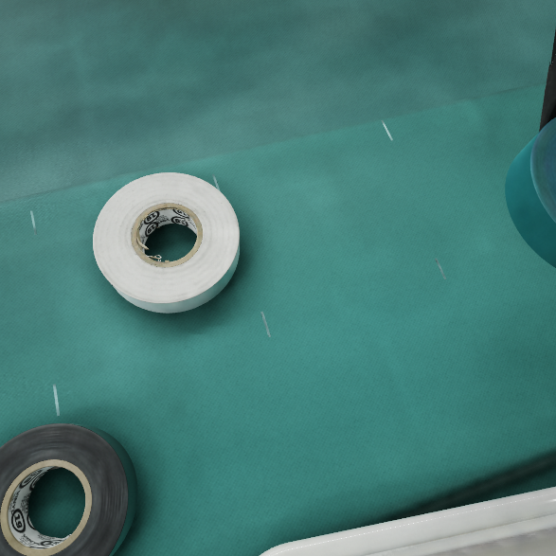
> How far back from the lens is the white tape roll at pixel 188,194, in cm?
Approx. 24.2 centimeters
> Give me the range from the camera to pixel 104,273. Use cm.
Approx. 22.4 centimeters
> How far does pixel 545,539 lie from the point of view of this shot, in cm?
Approx. 22.7 centimeters
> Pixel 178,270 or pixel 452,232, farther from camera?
Pixel 452,232
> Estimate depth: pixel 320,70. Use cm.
Approx. 32.9 centimeters
